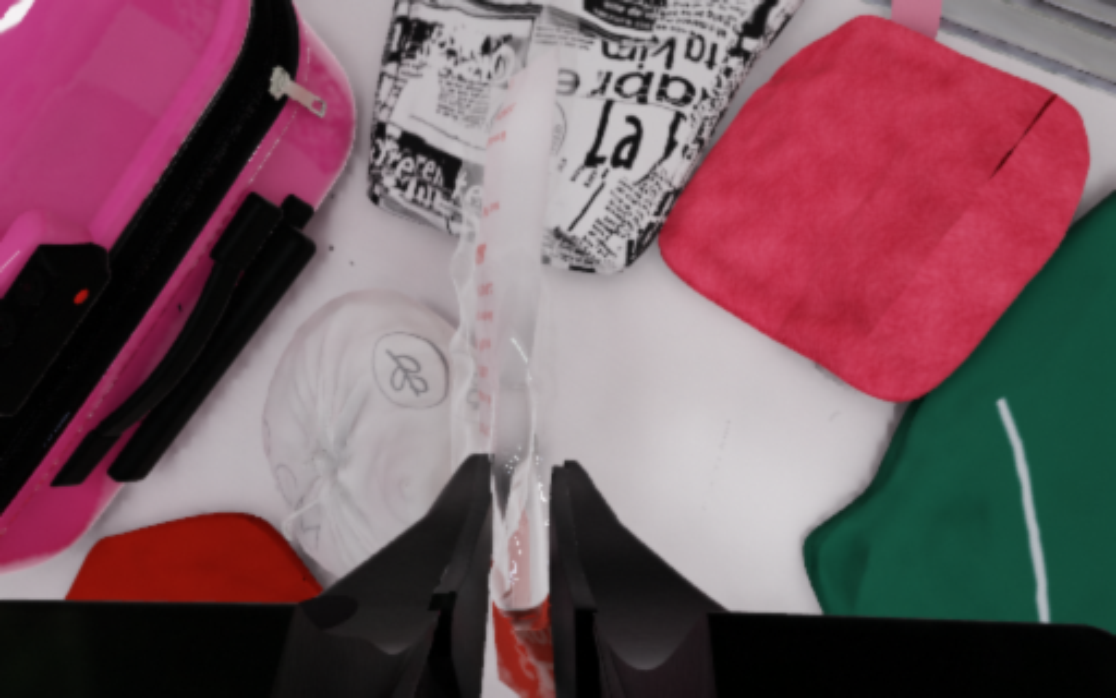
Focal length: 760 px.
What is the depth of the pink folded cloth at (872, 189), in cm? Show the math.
Actual size ≈ 17.5 cm
Opposite edges: (752, 94), (1012, 300)
Size in pixels = √((1012 − 752)² + (300 − 94)²) = 332 px
Distance = focal length × actual size ÷ size in pixels = 760 × 17.5 ÷ 332 = 40.1 cm
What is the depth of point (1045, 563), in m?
0.352
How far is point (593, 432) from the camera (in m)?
0.438
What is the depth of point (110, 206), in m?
0.343
